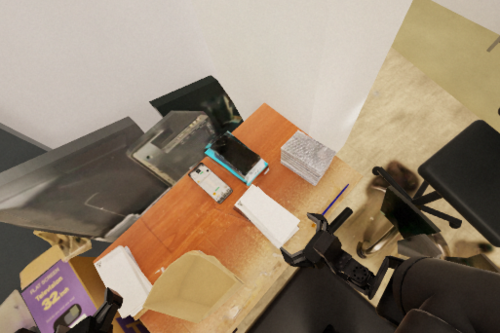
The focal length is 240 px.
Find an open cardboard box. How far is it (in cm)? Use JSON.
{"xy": [202, 275], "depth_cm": 71.2}
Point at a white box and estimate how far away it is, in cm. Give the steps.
Pixel: (252, 203)
Edge pixels: (243, 193), (291, 232)
Size in pixels = √((291 - 243)² + (232 - 193)²) = 62 px
Physical size ≈ 18.3 cm
Depth = focal length · physical size / size in pixels = 240 · 18.3 / 62 = 70.8 cm
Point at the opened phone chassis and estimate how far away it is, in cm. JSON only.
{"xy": [205, 182], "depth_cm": 80.4}
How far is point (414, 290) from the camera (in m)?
0.270
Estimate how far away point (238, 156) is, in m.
0.769
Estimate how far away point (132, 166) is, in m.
0.655
